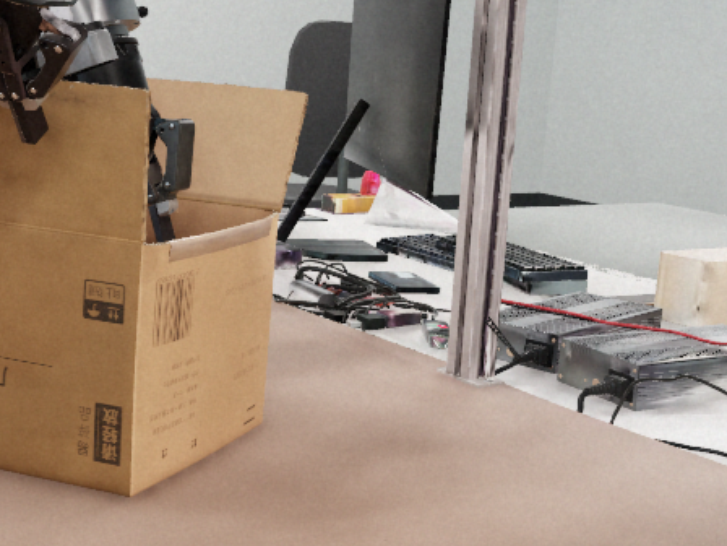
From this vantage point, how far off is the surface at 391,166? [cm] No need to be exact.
~208 centimetres

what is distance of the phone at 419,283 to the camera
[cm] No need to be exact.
~193 centimetres

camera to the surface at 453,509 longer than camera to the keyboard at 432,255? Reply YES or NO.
NO

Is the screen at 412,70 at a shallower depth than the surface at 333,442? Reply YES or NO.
NO

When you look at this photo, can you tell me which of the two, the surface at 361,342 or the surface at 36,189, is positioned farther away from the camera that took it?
The surface at 361,342

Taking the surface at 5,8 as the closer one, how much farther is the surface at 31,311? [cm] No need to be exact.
~14 centimetres

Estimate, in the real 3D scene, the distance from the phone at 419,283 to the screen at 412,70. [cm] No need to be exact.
~32 centimetres

